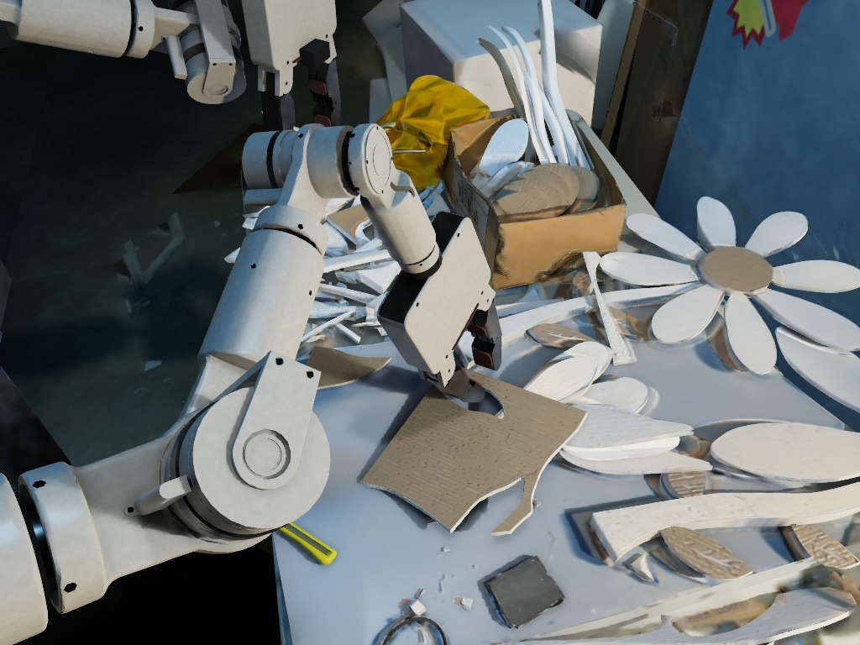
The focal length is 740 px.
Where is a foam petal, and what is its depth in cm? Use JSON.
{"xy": [612, 466], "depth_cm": 94.8}
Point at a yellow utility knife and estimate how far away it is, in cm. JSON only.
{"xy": [321, 552], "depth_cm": 88.5}
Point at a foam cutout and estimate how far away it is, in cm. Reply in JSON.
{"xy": [756, 512], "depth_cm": 89.4}
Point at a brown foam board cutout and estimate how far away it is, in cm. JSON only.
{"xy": [447, 468], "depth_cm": 95.3}
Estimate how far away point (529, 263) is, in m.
1.234
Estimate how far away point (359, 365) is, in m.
1.100
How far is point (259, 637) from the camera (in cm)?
140.7
